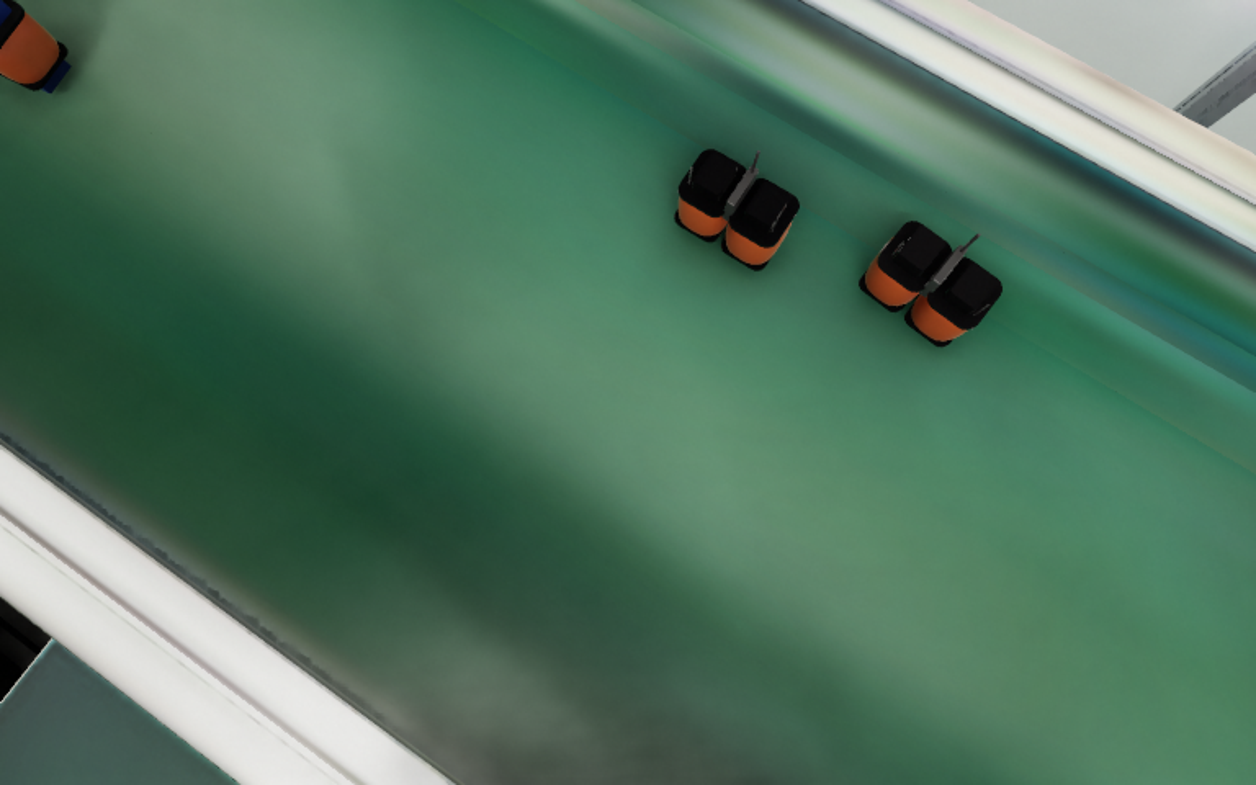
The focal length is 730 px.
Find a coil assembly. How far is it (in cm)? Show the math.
Location: (942, 319)
Endpoints: (889, 239), (987, 312)
Size in the image = sqrt((987 - 889)**2 + (312 - 239)**2) = 122 px
True size ~ 5.4 cm
Depth = focal length * true size / size in the image = 730 * 5.4 / 122 = 32.3 cm
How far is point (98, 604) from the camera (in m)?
0.323
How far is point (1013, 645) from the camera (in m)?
0.325
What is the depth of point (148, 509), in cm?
33.9
